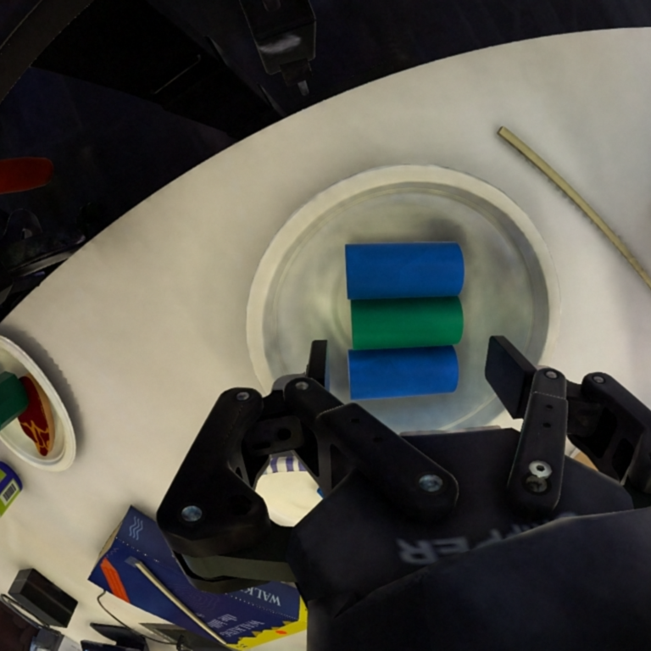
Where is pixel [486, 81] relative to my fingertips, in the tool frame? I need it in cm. 5.4 cm to the right / 14.1 cm up / 5.9 cm forward
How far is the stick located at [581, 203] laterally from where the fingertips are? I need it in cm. 12.3 cm to the right
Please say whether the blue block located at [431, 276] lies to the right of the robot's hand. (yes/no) yes
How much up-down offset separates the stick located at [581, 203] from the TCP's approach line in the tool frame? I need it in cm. 7.3 cm up
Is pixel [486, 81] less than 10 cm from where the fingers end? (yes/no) no
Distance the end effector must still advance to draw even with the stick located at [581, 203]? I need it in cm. approximately 5.5 cm
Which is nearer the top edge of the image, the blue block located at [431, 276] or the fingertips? the blue block located at [431, 276]
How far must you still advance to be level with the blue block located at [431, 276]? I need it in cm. approximately 2.2 cm
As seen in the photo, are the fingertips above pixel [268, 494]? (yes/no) yes
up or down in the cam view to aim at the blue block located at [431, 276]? up
